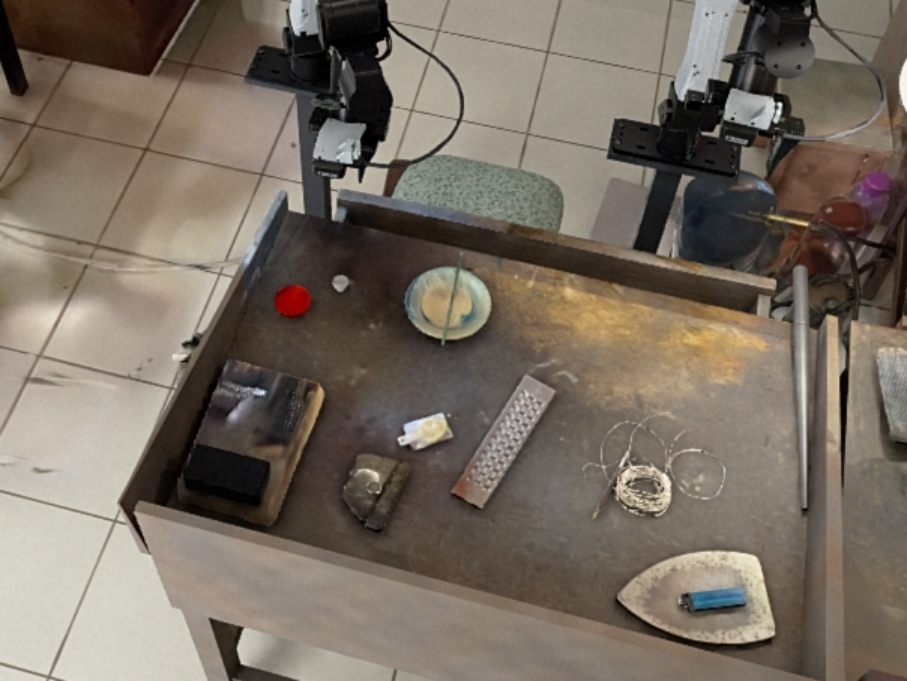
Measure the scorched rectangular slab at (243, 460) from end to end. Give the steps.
Physical span ~ 19.8 cm
Edges: (223, 512), (277, 373)
Apparent span = sqrt((277 - 223)**2 + (512 - 373)**2) = 149 px
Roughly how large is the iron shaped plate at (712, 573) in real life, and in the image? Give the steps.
Physical span ~ 18.9 cm
Edges: (616, 598), (768, 598)
Apparent span = 768 - 616 = 152 px
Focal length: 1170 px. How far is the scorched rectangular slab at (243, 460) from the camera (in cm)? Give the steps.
Distance = focal length * physical span / apparent span = 1170 * 19.8 / 149 = 155.5 cm
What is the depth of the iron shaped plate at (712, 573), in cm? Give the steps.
Distance = focal length * physical span / apparent span = 1170 * 18.9 / 152 = 145.5 cm
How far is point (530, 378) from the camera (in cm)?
162.4
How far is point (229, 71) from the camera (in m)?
3.10
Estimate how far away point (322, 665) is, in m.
2.16
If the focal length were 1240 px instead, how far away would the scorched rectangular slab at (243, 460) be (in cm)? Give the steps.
Distance = focal length * physical span / apparent span = 1240 * 19.8 / 149 = 164.8 cm
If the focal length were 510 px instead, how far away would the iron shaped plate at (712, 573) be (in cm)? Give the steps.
Distance = focal length * physical span / apparent span = 510 * 18.9 / 152 = 63.4 cm
